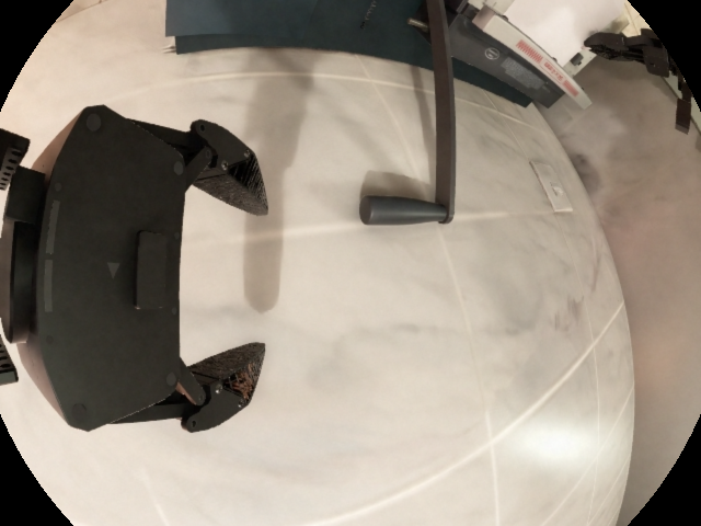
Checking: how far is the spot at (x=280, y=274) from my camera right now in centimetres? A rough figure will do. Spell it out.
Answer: Twenty-two centimetres
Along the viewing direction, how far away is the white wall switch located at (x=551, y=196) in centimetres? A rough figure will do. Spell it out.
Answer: Forty-one centimetres
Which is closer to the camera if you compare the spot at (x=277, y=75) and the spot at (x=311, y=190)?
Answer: The spot at (x=311, y=190)
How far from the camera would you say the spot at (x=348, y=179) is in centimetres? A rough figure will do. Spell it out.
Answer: Twenty-seven centimetres
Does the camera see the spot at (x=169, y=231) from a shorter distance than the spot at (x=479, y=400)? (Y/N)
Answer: Y
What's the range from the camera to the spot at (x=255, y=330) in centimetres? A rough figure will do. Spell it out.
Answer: Twenty centimetres
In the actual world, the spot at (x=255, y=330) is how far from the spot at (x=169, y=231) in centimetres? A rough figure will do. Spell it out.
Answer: Fifteen centimetres
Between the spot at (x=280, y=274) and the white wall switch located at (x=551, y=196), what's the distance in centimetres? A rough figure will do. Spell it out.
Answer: Fifty-two centimetres
